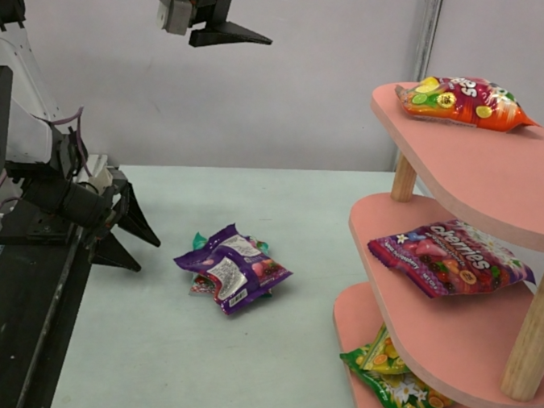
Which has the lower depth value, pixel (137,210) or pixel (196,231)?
Pixel (137,210).
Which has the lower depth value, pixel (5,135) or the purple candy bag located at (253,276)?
Pixel (5,135).
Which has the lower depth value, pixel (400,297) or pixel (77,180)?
Pixel (400,297).
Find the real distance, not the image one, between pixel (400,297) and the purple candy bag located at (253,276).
30.1 cm.
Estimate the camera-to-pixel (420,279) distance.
57.4 cm.
